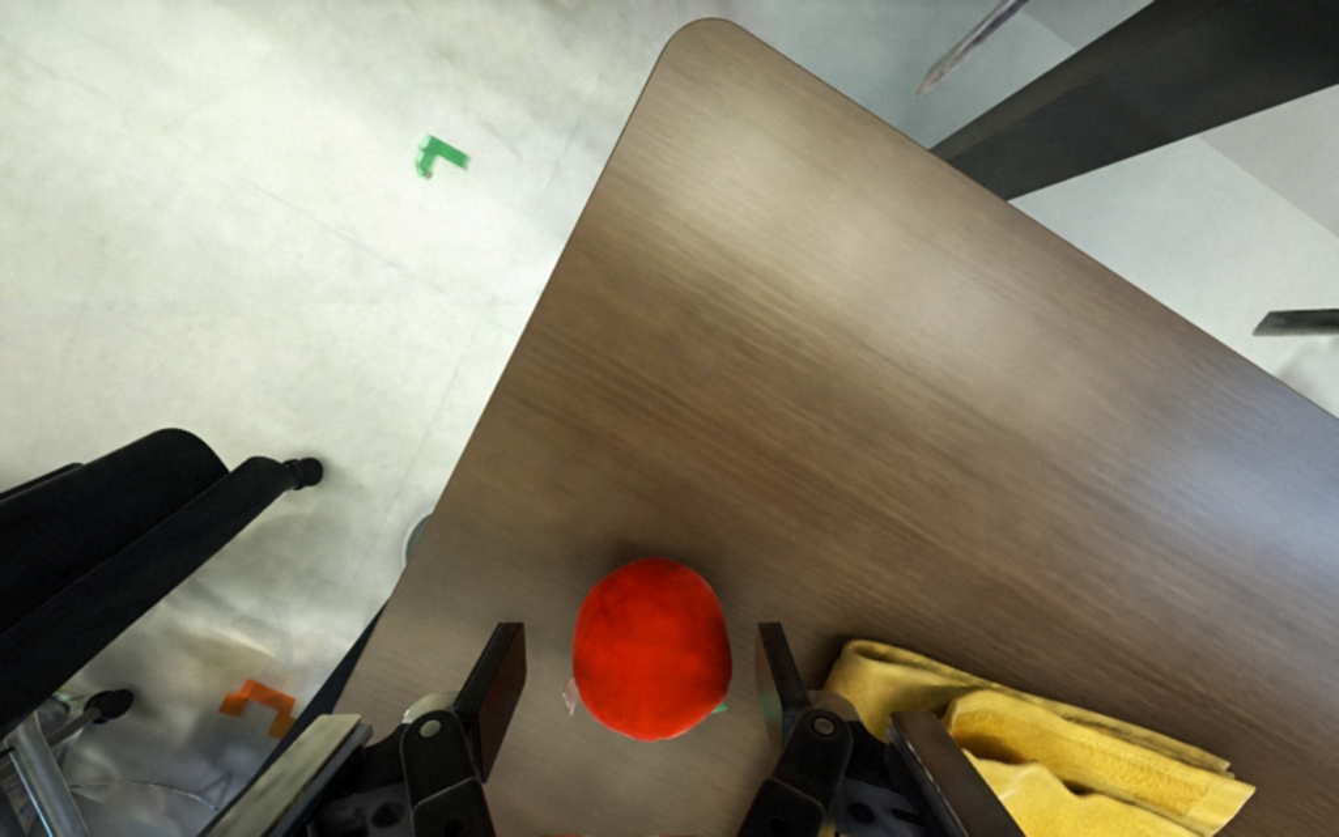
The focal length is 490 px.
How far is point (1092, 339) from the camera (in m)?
0.16
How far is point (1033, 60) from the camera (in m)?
0.77
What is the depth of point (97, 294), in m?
0.85
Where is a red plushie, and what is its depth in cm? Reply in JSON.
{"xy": [628, 658], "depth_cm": 13.3}
